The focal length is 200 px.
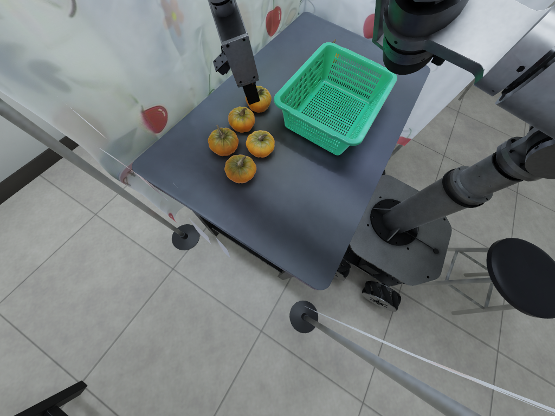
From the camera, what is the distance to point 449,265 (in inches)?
50.83

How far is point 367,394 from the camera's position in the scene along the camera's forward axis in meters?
1.003

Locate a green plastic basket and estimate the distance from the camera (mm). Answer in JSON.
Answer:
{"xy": [357, 132], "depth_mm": 559}

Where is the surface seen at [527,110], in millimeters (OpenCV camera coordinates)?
(209, -81, 167)

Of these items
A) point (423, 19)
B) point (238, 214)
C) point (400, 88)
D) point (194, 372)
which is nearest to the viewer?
point (423, 19)

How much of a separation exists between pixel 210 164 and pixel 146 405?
45.75 inches

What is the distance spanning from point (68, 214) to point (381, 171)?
1686mm

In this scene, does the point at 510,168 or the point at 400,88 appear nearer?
the point at 510,168

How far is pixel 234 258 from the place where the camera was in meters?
1.191

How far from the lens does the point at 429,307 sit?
1185 mm

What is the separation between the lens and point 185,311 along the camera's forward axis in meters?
1.068

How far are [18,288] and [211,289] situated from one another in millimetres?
979

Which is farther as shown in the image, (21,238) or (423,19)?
(21,238)

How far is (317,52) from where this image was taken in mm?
623

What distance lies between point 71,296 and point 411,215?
5.612 feet

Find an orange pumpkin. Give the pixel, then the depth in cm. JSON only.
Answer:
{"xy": [246, 170], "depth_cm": 50.4}

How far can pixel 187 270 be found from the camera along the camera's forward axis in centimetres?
114.4

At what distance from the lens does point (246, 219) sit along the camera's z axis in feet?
1.675

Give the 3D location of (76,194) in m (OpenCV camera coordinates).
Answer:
(-1.256, -0.086, 1.251)
